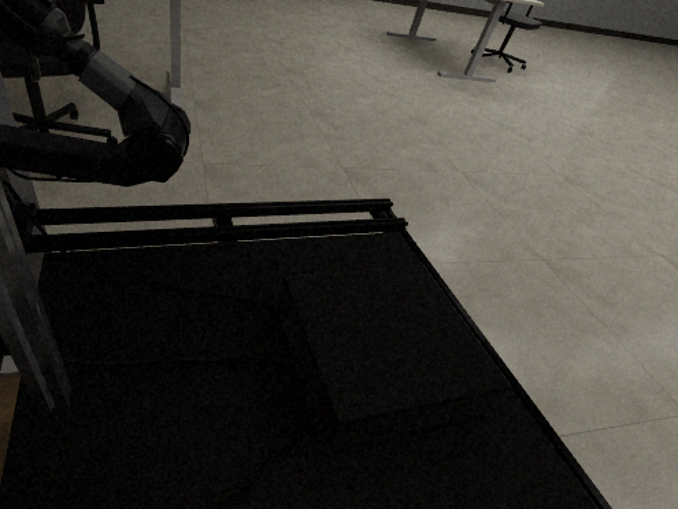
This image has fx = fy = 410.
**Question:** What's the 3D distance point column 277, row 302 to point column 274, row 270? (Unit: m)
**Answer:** 0.082m

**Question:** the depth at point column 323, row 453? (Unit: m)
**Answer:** 0.478m

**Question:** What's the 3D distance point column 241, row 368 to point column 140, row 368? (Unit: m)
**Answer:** 0.127m

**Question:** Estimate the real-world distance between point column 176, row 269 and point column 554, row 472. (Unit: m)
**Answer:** 0.574m

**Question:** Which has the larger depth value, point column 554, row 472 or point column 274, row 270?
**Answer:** point column 274, row 270

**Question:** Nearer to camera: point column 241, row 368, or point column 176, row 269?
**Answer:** point column 241, row 368

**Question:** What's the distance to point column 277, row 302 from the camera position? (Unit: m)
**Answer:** 0.605m

